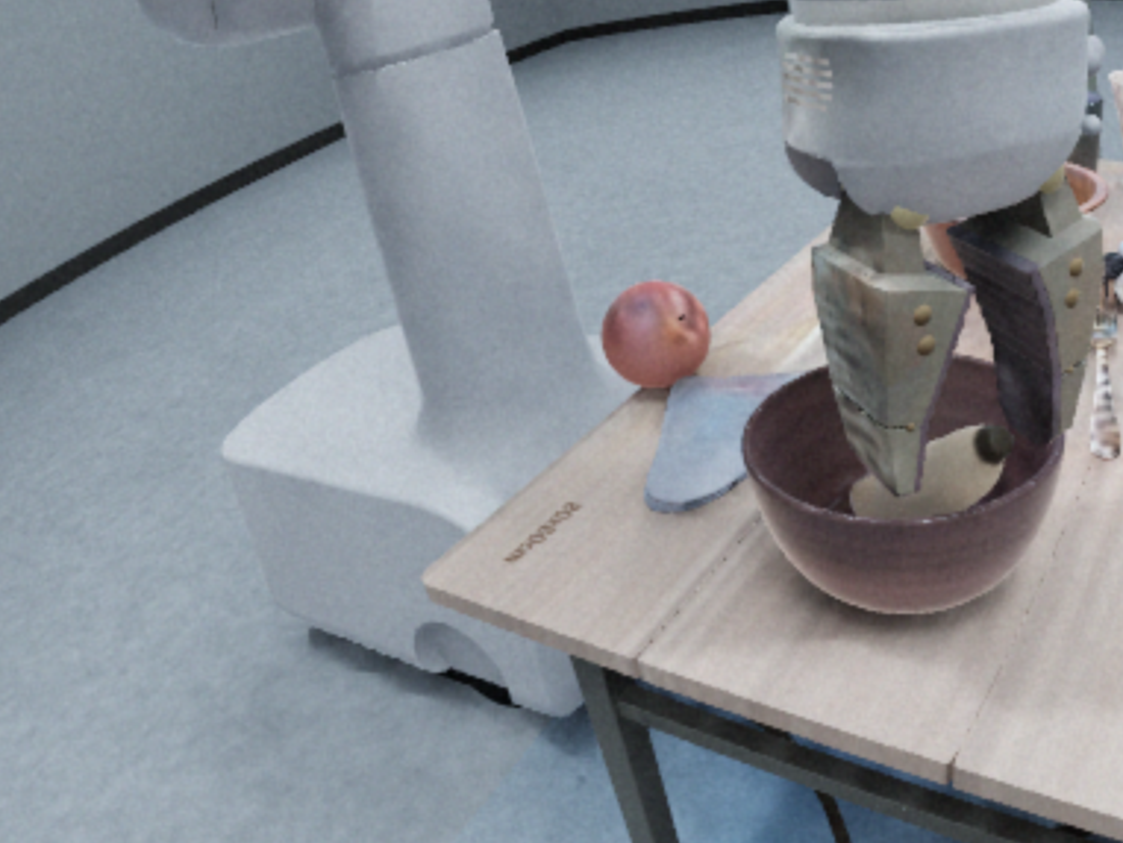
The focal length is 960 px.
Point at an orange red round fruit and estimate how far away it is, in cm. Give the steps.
Position in the image: (648, 324)
Opposite edges: (617, 373), (693, 296)
Apparent size = √((693 - 617)² + (373 - 296)²) = 108 px
Physical size ≈ 7.0 cm
Distance = focal length · physical size / apparent size = 960 · 7.0 / 108 = 62.2 cm
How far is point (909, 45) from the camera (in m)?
0.21
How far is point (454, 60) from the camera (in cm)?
73.7
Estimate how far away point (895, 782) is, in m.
0.47
